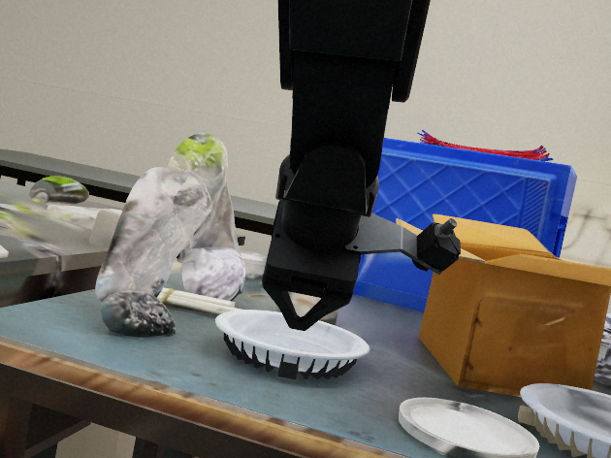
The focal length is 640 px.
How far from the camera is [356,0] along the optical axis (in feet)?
1.035

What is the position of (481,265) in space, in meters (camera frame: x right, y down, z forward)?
(0.191, 0.039, 0.696)

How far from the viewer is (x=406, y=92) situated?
37.5 cm

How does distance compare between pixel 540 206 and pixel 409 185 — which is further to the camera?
pixel 409 185

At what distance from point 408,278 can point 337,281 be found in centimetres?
70.1

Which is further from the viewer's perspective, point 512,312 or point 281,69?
point 512,312

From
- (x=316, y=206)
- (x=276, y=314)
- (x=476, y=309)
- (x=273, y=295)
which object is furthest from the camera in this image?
(x=276, y=314)

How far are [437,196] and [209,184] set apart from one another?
412mm

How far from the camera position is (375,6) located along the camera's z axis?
317 millimetres

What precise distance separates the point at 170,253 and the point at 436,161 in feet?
1.838

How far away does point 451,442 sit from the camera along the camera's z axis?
0.506 m

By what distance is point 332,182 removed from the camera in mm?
406

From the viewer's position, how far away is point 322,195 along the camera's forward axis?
414 millimetres

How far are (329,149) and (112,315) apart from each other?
1.161 ft

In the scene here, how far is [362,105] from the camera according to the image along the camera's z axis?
37.5 centimetres

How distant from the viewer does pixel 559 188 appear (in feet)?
3.345

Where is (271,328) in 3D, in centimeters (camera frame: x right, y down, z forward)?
(-4.0, 11.5, 73.9)
